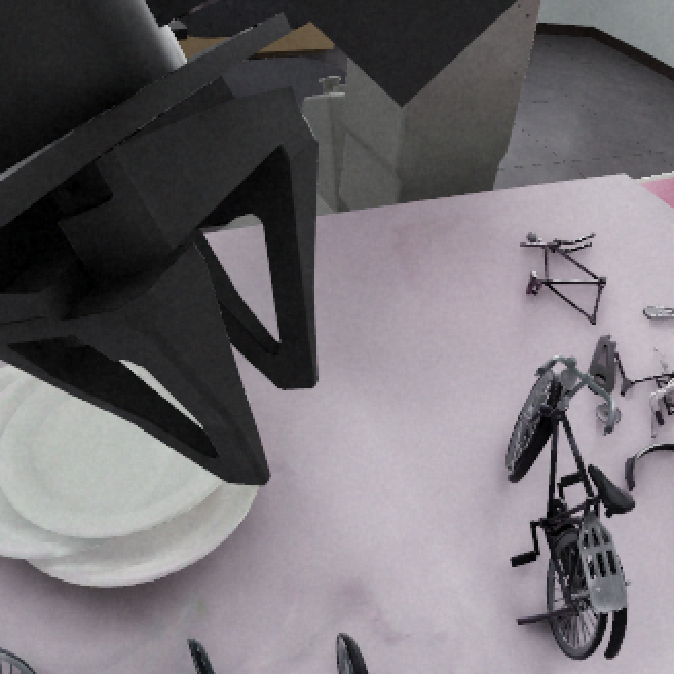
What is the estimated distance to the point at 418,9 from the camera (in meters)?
0.07

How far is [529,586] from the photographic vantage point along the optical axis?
31.0cm

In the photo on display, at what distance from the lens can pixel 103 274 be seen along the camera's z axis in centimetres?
11.3

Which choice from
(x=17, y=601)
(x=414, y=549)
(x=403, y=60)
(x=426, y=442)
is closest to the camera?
(x=403, y=60)

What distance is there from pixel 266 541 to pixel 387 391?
0.439ft

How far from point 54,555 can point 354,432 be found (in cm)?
19.0

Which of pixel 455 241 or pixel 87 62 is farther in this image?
pixel 455 241

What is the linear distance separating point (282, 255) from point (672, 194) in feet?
2.20

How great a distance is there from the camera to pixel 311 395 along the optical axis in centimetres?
39.8

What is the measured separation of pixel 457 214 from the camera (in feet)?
1.88

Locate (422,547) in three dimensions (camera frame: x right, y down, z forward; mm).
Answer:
(46, 116, 325)

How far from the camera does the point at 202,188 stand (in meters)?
0.12

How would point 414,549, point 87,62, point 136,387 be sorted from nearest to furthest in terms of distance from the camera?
1. point 87,62
2. point 136,387
3. point 414,549

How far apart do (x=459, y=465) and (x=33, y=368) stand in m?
0.28

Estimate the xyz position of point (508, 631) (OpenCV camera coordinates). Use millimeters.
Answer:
(87, 154, 290)

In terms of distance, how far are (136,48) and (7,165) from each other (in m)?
0.04

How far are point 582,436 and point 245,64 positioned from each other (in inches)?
57.56

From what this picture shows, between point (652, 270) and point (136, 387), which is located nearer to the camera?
point (136, 387)

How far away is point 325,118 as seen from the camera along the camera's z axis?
0.97 metres

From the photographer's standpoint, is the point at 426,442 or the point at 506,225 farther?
the point at 506,225

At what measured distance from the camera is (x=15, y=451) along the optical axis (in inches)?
12.42

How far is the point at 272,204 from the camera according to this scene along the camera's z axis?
6.02 inches

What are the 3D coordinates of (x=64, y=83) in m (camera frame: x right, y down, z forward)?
(-0.051, -0.046, 0.102)
